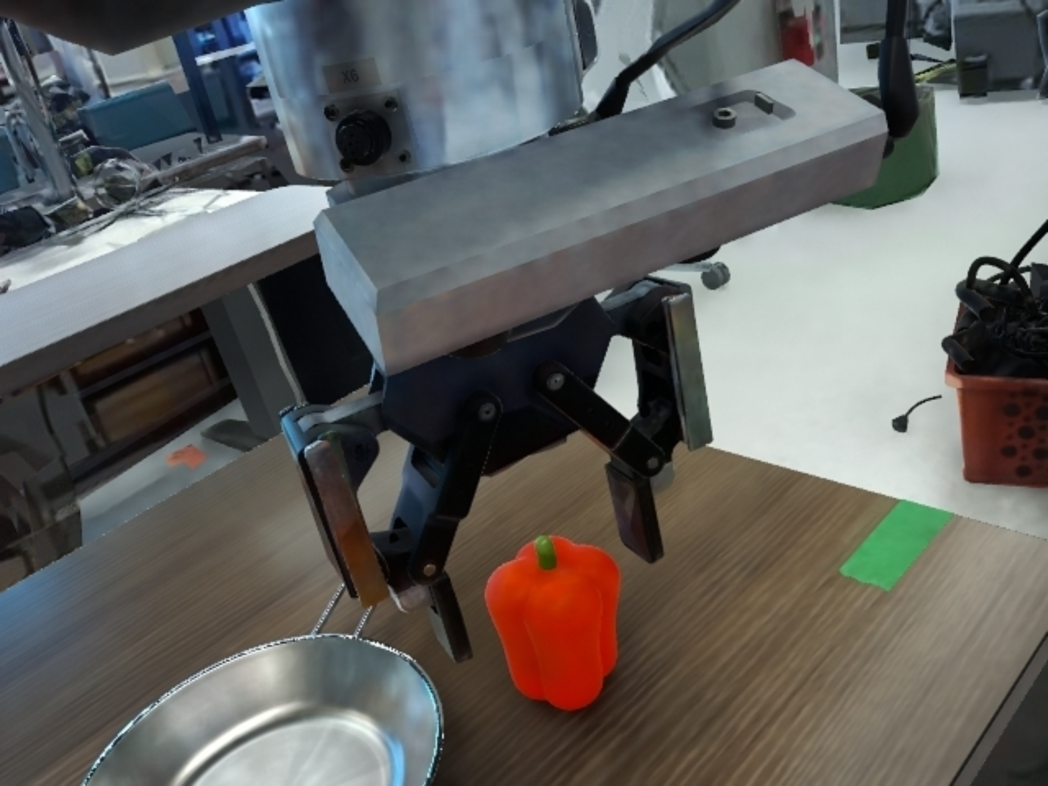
[request] Estimate the red bell pepper's real width, not how big it looks in the image.
[reply] 4.8 cm
[request] Looking at this photo, what's the depth of the red bell pepper?
[reply] 35.0 cm
